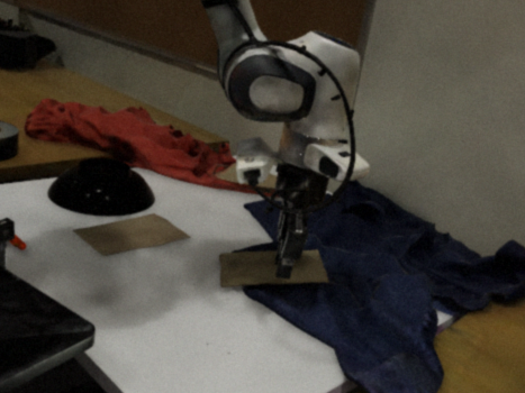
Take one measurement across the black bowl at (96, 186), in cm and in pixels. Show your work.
Actual span ≈ 18.4 cm
Edge pixels: (49, 187), (150, 187)
Span in the image = 150 - 49 = 101 px
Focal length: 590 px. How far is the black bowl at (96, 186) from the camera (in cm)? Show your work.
Depth = focal length * actual span / span in the image = 590 * 18.4 / 101 = 107.5 cm
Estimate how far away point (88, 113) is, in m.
1.389
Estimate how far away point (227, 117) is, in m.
1.667
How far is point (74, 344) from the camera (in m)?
0.603
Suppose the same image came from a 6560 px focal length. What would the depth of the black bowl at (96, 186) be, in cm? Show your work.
Depth = focal length * actual span / span in the image = 6560 * 18.4 / 101 = 1195.1 cm
